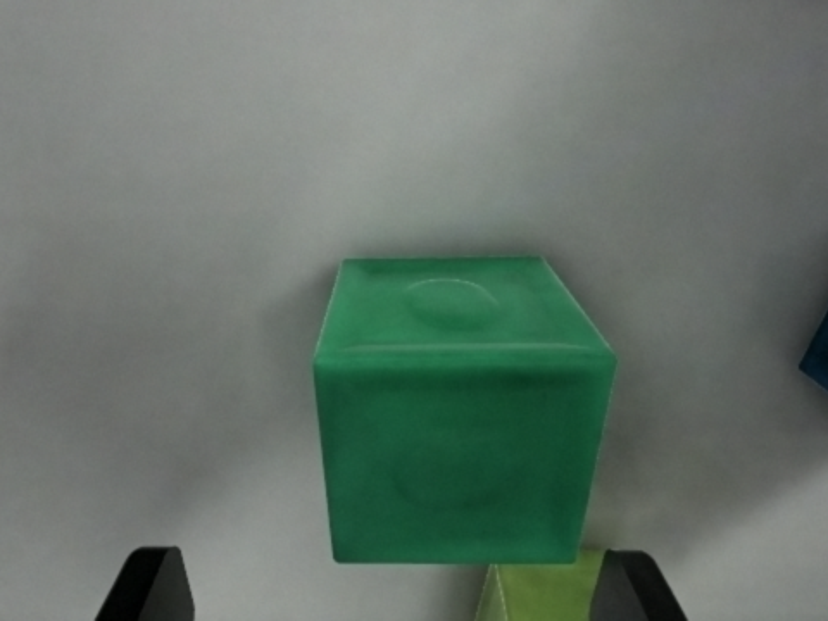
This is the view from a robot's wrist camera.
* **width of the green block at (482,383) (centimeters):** 5.2
